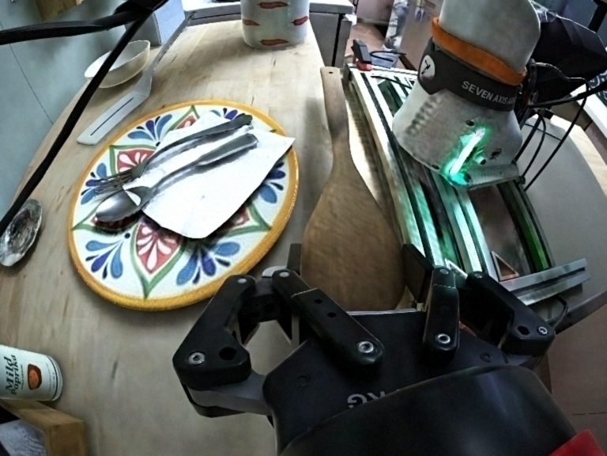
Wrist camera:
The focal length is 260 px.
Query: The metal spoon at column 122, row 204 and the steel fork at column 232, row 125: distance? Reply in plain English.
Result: They're about 150 millimetres apart.
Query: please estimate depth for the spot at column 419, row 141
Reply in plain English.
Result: Maybe 295 millimetres.
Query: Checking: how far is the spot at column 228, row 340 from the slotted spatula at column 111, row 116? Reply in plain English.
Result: Looks like 430 millimetres.
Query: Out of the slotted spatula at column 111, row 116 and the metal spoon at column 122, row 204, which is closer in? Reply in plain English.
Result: The nearer one is the metal spoon.
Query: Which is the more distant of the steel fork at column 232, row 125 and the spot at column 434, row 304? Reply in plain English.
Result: The steel fork at column 232, row 125 lies farther out.
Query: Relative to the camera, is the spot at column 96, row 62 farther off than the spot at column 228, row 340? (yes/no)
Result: Yes.
